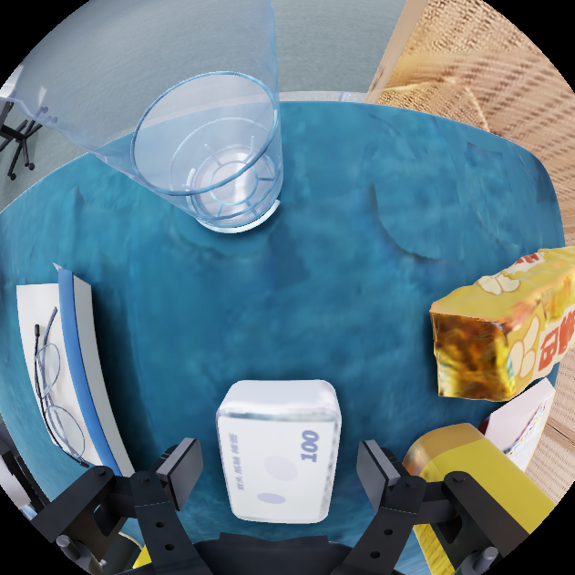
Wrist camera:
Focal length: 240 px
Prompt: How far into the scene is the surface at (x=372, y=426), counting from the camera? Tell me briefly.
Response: Approximately 11.9 cm.

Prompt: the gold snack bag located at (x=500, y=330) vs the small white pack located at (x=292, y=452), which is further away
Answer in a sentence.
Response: I'd go with the small white pack.

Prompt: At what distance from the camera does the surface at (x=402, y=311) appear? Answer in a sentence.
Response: The camera is 11.6 cm from the surface at (x=402, y=311).

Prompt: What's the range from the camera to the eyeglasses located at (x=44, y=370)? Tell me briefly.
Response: Looks like 10.4 cm.

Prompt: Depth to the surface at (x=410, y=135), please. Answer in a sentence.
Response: I'd estimate 11.2 cm.

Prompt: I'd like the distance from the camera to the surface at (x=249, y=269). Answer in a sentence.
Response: It's roughly 11.6 cm from the lens.

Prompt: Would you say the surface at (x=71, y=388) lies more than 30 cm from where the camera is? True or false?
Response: false

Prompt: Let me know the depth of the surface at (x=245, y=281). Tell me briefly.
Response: 11.6 cm or so.

